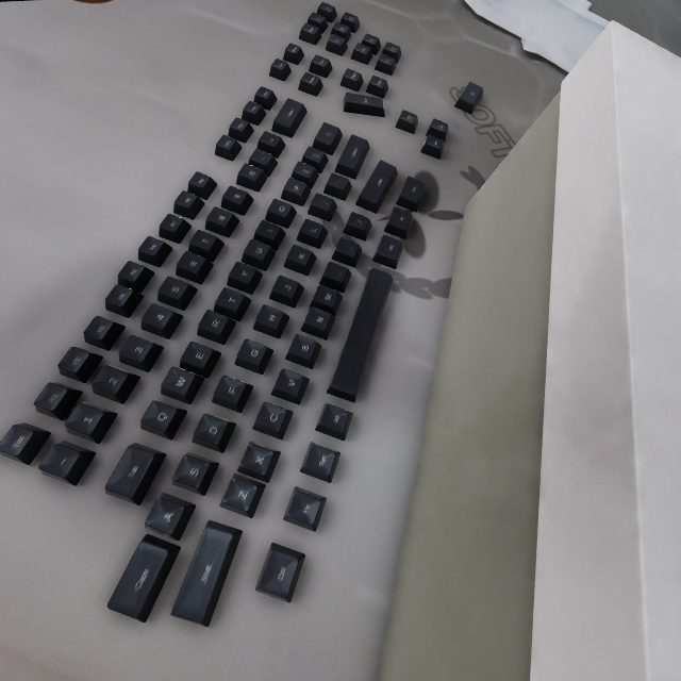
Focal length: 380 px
<question>Pixel column 469, row 486 or pixel column 295, row 371: which one is nearer the camera? Answer in a sentence.</question>
<answer>Depth-wise, of pixel column 469, row 486 and pixel column 295, row 371, the nearer is pixel column 469, row 486.</answer>
<question>what's the real distance pixel column 491, row 520 to pixel column 660, row 460
Answer in centimeters. Answer in a sentence.</question>
<answer>distance from pixel column 491, row 520 to pixel column 660, row 460 is roughly 6.0 cm</answer>
<question>From this vantage point, how far off is pixel column 186, row 529 (centimeters)? Answer in a sentence.</question>
<answer>The image puts pixel column 186, row 529 at a depth of 18.2 cm.</answer>
<question>Tell me how far into the scene pixel column 533, row 641 sits, measured from the camera. Answer in centimeters. Answer in a sentence.</question>
<answer>As far as I can tell, pixel column 533, row 641 is 10.0 cm from the camera.</answer>
<question>is pixel column 371, row 417 closer than 14 cm to the camera</question>
<answer>no</answer>
<question>What's the depth of pixel column 491, row 520 in this frame (centimeters)? Answer in a sentence.</question>
<answer>From the lens, pixel column 491, row 520 is about 13.5 cm away.</answer>
